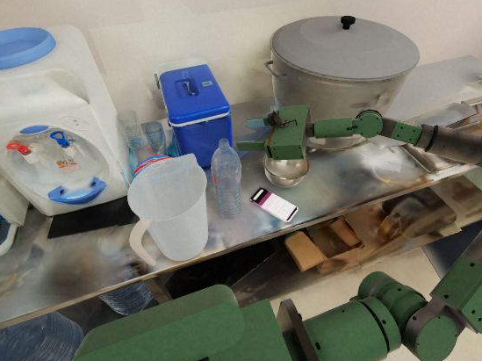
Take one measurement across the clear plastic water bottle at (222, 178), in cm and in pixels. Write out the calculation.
Actual size: about 8.6 cm
Endpoints: (212, 179), (241, 177)
Size in the image = sqrt((241 - 212)^2 + (179 - 177)^2) = 29 px
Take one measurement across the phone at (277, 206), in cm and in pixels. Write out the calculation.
Actual size: about 16.0 cm
Endpoints: (254, 192), (293, 216)
Size in the image = sqrt((293 - 254)^2 + (216 - 192)^2) = 46 px
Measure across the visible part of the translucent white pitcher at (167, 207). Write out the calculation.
Actual size: about 30.0 cm
Endpoints: (165, 159), (170, 259)
Size in the image = sqrt((170 - 165)^2 + (259 - 159)^2) = 100 px
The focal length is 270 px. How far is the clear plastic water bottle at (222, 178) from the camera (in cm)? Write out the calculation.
Distance = focal length * actual size / size in the image = 270 * 8.6 / 29 = 80.1 cm
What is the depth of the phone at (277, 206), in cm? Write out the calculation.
Distance = focal length * actual size / size in the image = 270 * 16.0 / 46 = 93.9 cm
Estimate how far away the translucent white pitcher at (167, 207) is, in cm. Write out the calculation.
Distance = focal length * actual size / size in the image = 270 * 30.0 / 100 = 81.0 cm
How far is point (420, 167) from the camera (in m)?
1.09
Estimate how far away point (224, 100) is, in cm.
93.7
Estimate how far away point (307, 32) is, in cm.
97.8
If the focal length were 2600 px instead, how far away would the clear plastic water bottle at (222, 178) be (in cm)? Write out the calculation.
Distance = focal length * actual size / size in the image = 2600 * 8.6 / 29 = 771.0 cm
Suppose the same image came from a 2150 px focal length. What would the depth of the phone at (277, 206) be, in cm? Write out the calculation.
Distance = focal length * actual size / size in the image = 2150 * 16.0 / 46 = 747.8 cm
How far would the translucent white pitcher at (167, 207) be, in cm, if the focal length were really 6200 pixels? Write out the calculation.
Distance = focal length * actual size / size in the image = 6200 * 30.0 / 100 = 1860.0 cm
